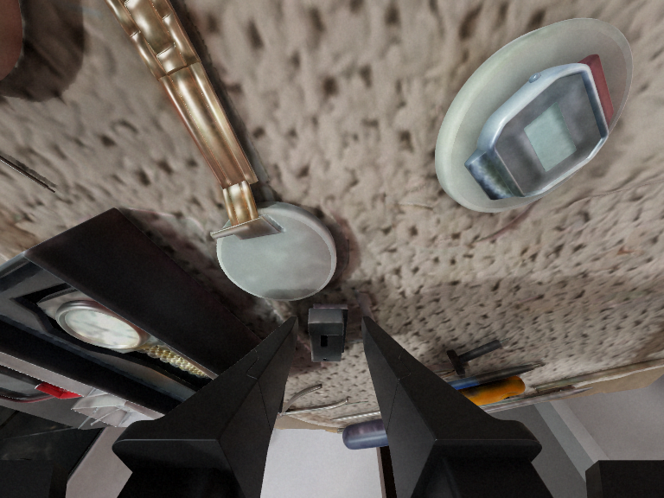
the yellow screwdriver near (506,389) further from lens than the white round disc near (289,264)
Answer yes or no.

Yes.

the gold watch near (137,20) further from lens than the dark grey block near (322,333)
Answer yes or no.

No.

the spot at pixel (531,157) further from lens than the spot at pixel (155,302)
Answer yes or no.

No.

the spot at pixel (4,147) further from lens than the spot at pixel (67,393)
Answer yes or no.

No.

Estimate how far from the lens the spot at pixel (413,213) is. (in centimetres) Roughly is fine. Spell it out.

Ten centimetres.

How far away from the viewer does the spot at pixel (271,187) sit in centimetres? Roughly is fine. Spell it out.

Nine centimetres.

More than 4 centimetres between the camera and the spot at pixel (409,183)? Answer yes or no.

Yes.

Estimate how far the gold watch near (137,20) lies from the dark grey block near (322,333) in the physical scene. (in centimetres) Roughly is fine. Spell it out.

Fourteen centimetres.

